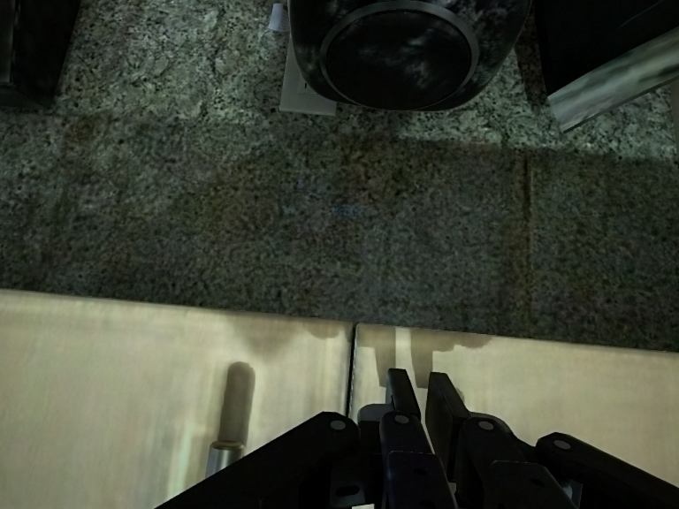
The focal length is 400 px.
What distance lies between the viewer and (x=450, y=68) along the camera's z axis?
1.240 feet

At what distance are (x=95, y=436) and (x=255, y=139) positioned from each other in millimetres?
424

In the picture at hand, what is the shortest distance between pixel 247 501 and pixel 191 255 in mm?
446

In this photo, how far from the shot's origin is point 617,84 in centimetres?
39.3

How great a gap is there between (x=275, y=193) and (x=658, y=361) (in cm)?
41.8

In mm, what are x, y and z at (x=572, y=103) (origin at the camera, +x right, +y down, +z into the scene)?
(252, -163, 434)

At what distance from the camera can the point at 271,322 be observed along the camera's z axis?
0.181 meters

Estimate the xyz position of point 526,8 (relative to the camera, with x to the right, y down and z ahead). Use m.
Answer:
(0.153, -0.202, 0.330)

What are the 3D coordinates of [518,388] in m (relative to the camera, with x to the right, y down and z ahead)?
(0.078, 0.058, 0.174)

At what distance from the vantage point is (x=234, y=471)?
86 mm

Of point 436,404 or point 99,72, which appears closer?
point 436,404

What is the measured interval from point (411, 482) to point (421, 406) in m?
0.097

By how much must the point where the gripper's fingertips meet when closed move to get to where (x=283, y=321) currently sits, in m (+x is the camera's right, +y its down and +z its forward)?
(-0.055, -0.026, 0.022)

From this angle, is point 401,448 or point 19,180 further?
point 19,180

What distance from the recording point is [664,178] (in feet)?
1.685

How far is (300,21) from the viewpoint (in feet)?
1.172

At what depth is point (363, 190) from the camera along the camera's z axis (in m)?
0.510

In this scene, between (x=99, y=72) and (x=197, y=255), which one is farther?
(x=99, y=72)

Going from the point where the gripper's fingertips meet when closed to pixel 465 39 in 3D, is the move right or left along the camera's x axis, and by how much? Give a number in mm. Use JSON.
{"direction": "right", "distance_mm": 81}

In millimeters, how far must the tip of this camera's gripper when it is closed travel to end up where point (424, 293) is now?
330

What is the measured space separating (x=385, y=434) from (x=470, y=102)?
0.527 m

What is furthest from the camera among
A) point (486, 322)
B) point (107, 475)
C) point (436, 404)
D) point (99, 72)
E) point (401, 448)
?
point (99, 72)

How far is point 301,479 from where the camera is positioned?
0.302 ft

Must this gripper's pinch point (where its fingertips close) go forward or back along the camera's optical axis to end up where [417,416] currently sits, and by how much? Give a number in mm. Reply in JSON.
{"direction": "back", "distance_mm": 37}

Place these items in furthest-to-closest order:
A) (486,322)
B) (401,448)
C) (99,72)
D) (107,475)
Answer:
(99,72) > (486,322) > (107,475) > (401,448)

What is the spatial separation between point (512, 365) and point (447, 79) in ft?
1.016

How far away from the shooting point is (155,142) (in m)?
0.526
